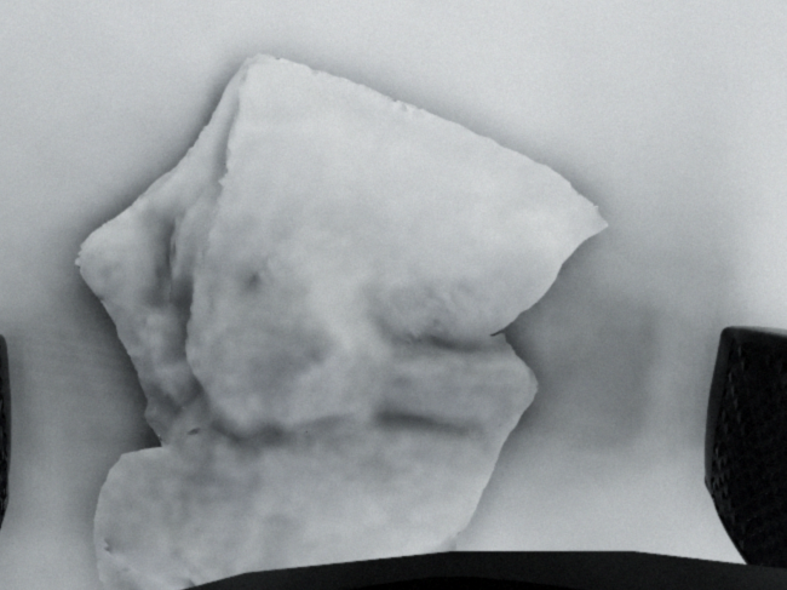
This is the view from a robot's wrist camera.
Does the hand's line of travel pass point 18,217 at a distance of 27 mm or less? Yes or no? no
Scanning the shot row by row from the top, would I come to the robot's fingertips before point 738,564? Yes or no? yes
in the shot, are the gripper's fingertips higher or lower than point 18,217 lower
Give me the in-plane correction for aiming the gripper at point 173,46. left 22 mm, then up 44 mm
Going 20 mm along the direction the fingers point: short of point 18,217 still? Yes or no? no
